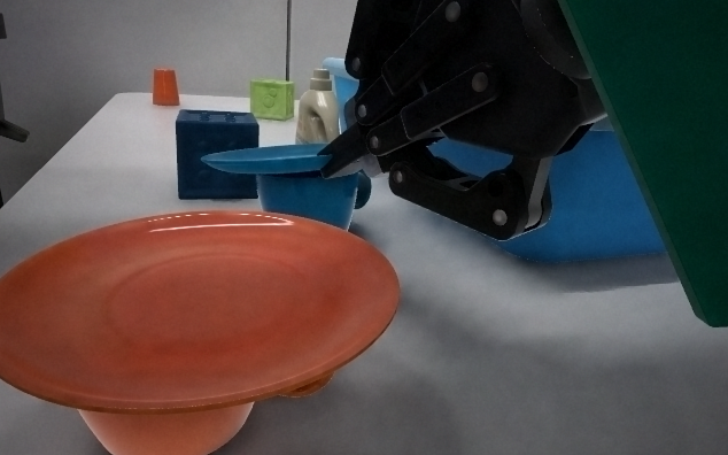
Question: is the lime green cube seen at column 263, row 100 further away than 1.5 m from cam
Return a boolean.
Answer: false

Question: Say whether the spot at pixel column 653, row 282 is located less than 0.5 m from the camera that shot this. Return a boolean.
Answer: true

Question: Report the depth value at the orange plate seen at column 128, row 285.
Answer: 0.125 m

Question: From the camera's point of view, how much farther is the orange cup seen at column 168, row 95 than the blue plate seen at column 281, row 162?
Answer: 0.523 m

